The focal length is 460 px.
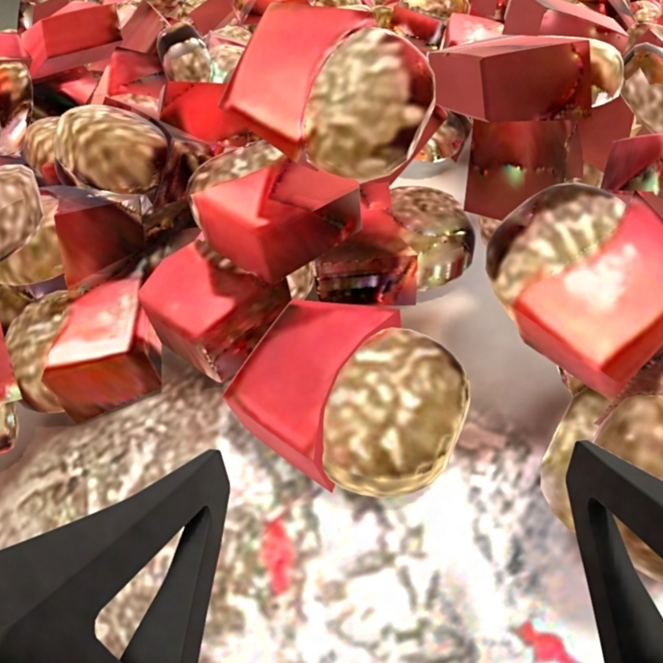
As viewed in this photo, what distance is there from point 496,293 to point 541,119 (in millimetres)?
78

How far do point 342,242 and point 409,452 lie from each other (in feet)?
0.382

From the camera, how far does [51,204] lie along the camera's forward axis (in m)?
0.208

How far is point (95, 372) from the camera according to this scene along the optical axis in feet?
0.644

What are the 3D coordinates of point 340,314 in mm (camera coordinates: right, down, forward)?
(4, -7, 198)

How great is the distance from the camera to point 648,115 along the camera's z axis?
16.3 cm

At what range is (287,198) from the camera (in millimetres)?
203

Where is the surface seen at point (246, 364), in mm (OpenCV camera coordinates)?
(-35, 14, 192)

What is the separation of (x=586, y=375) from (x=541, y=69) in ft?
0.412

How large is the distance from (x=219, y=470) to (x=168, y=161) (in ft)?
0.535

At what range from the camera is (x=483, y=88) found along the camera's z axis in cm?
16.0

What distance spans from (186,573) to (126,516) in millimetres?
30

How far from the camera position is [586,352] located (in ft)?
0.473

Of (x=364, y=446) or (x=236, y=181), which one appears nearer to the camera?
(x=364, y=446)

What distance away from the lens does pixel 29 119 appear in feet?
0.815

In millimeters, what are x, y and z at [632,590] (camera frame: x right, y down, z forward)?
(61, 59, 75)

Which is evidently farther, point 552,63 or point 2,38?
point 2,38

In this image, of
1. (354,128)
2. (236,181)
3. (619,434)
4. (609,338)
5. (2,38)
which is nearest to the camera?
(619,434)

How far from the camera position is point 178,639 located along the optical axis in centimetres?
8.4

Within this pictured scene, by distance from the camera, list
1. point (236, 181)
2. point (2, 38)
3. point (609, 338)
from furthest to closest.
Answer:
point (2, 38) > point (236, 181) > point (609, 338)

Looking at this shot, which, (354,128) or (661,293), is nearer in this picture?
(661,293)

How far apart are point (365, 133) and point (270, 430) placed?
0.403 ft

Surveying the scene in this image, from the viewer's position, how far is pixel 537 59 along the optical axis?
0.498 feet
